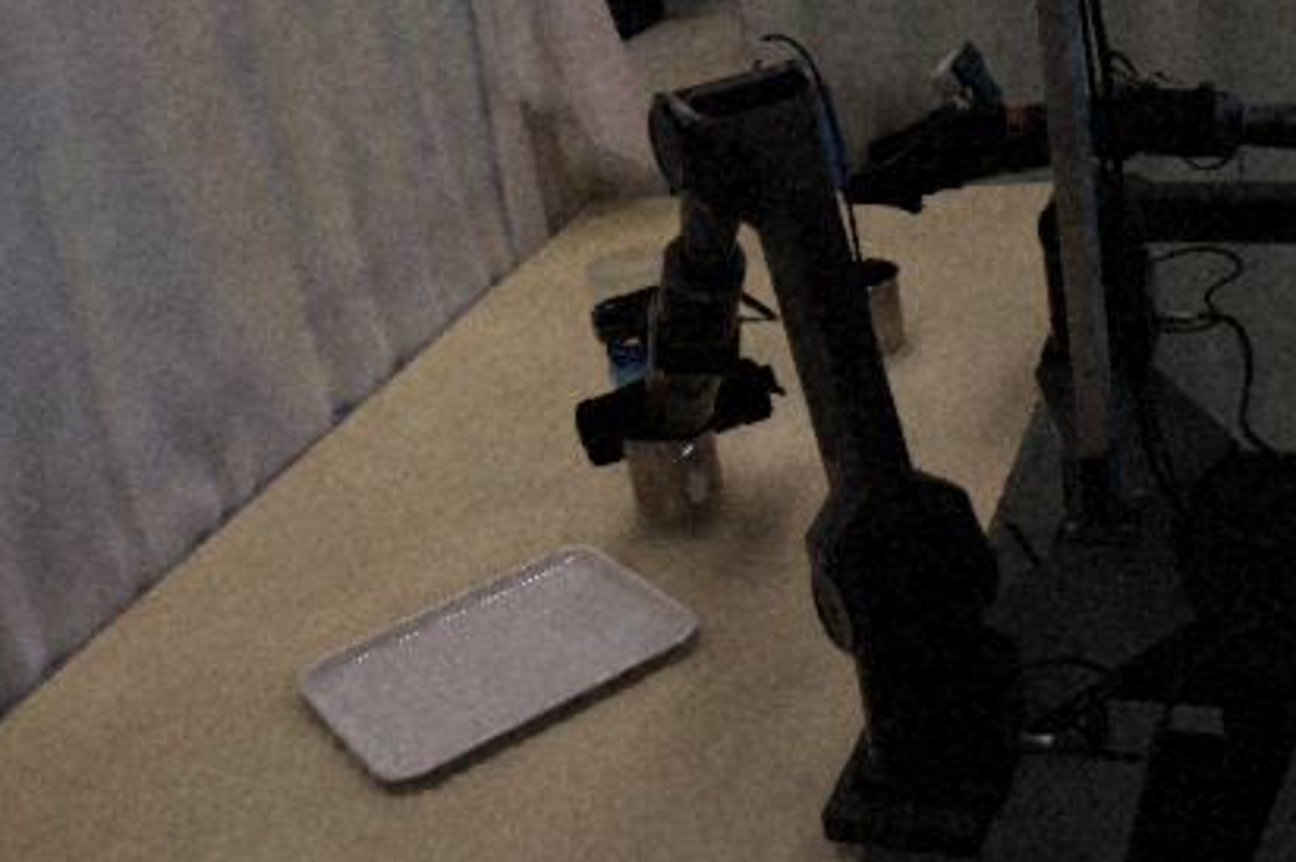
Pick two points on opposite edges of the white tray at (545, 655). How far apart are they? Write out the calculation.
Actual size ≈ 25.9 cm
Edge pixels: (337, 733), (644, 579)
Size in pixels = sqrt((644 - 337)^2 + (733 - 579)^2) = 343 px
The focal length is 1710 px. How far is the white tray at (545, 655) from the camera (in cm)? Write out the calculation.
Depth = focal length * actual size / size in pixels = 1710 * 25.9 / 343 = 129.1 cm
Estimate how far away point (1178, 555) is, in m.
1.25
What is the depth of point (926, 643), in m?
0.98
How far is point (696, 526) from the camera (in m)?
1.43
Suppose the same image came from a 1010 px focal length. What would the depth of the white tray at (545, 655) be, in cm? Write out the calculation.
Depth = focal length * actual size / size in pixels = 1010 * 25.9 / 343 = 76.3 cm
